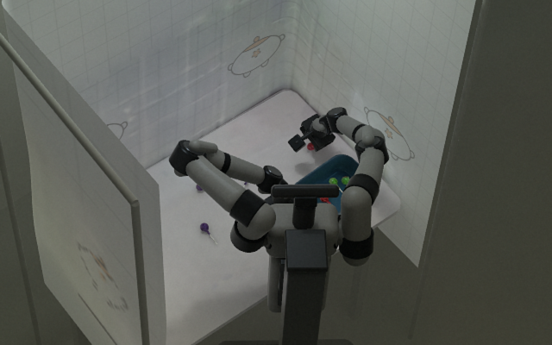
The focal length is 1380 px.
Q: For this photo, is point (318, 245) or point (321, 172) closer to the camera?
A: point (318, 245)
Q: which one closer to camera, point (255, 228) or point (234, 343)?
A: point (255, 228)
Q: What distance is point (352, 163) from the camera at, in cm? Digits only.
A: 436
